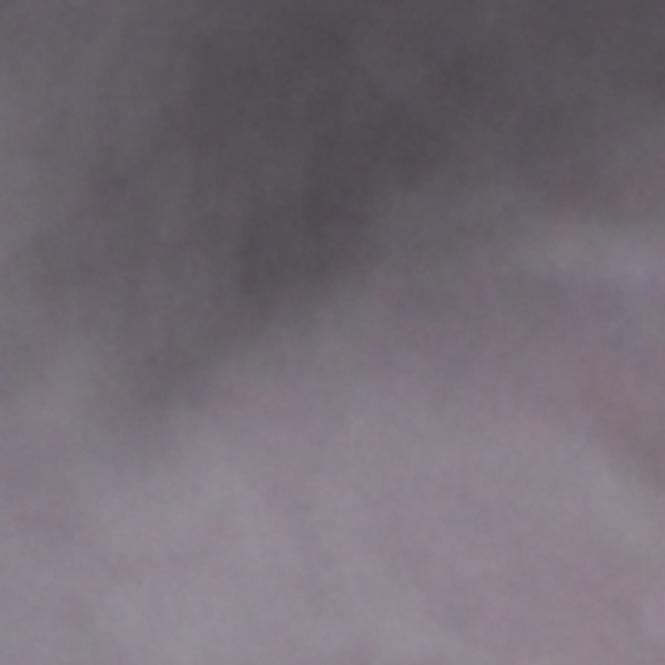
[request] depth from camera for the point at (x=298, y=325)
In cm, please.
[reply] 25.5 centimeters.
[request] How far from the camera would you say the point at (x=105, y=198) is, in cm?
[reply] Depth: 25.5 centimeters.
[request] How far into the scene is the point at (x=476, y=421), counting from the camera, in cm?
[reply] Its depth is about 25.5 centimeters.
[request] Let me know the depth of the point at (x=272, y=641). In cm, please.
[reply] About 25.6 centimeters from the camera.
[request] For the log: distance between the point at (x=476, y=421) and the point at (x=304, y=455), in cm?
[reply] Around 3.0 centimeters.
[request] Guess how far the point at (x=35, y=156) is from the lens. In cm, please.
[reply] 25.6 centimeters or so.
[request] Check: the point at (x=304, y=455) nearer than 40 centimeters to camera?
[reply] yes
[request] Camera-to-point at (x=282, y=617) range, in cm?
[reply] Around 25.6 centimeters.
